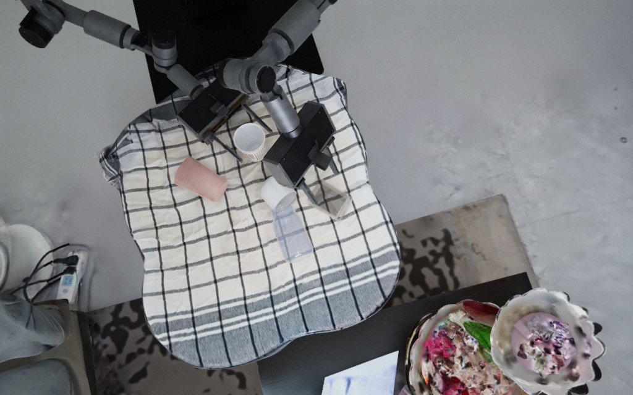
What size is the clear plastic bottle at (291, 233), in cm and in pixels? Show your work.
Actual size ≈ 13.2 cm
Edge pixels: (281, 205), (301, 260)
Size in pixels = √((301 - 281)² + (260 - 205)²) = 59 px
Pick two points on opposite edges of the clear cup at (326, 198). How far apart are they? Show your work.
Actual size ≈ 9.3 cm
Edge pixels: (312, 190), (346, 211)
Size in pixels = √((346 - 312)² + (211 - 190)²) = 40 px
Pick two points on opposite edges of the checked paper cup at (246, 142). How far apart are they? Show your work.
Actual size ≈ 7.0 cm
Edge pixels: (234, 144), (265, 141)
Size in pixels = √((265 - 234)² + (144 - 141)²) = 31 px
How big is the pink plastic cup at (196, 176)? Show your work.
Actual size ≈ 11.9 cm
Edge pixels: (178, 167), (224, 191)
Size in pixels = √((224 - 178)² + (191 - 167)²) = 52 px
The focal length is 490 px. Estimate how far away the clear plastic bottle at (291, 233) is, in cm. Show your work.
Depth = focal length × actual size / size in pixels = 490 × 13.2 / 59 = 109.6 cm
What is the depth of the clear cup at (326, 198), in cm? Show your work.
Depth = focal length × actual size / size in pixels = 490 × 9.3 / 40 = 113.9 cm
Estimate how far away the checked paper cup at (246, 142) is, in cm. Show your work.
Depth = focal length × actual size / size in pixels = 490 × 7.0 / 31 = 110.6 cm
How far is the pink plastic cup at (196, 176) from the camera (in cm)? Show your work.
Depth = focal length × actual size / size in pixels = 490 × 11.9 / 52 = 112.1 cm
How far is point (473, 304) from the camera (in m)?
1.064
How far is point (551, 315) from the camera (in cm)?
93.6
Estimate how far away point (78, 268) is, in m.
1.620
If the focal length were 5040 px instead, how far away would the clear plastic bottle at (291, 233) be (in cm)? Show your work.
Depth = focal length × actual size / size in pixels = 5040 × 13.2 / 59 = 1127.6 cm
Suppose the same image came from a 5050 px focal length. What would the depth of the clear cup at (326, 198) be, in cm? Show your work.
Depth = focal length × actual size / size in pixels = 5050 × 9.3 / 40 = 1174.1 cm
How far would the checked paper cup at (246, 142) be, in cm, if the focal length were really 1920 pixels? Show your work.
Depth = focal length × actual size / size in pixels = 1920 × 7.0 / 31 = 433.5 cm
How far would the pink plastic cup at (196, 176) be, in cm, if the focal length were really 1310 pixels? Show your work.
Depth = focal length × actual size / size in pixels = 1310 × 11.9 / 52 = 299.8 cm
